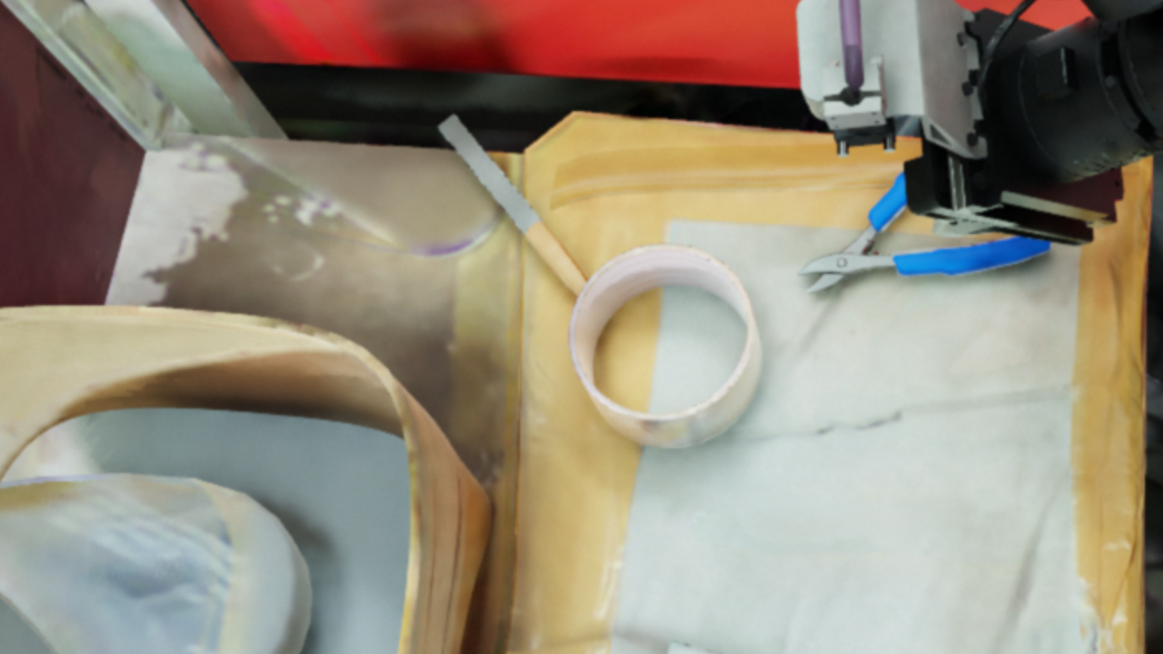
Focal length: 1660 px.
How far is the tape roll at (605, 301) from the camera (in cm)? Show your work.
True span ≈ 9.8 cm
Edge pixels: (640, 247), (690, 446)
Span in the image = √((690 - 640)² + (446 - 247)²) = 205 px
Distance from the camera = focal length · true span / span in the image = 1660 · 9.8 / 205 = 79.4 cm
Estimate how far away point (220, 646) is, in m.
0.63
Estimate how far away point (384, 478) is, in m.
0.72
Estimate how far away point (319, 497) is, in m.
0.72
